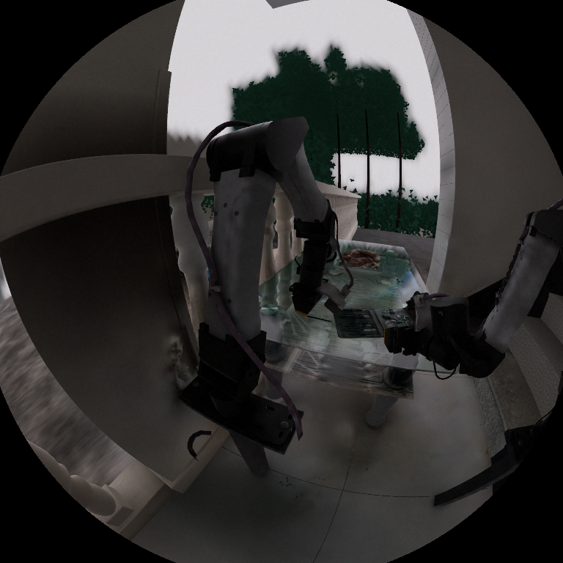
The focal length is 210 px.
**Question:** What's the depth to the point at (420,305) (millimeters)?
**Answer:** 347

**Question:** Guess how far the dark green manicure case located at (378,320) is from the lens. Answer in millimeters.
**Answer:** 516

**Question:** The point at (202,145) — depth (millimeters)?
**Answer:** 196

**Question:** Estimate the camera's range to the point at (237,182). Answer in millimeters.
**Answer:** 196

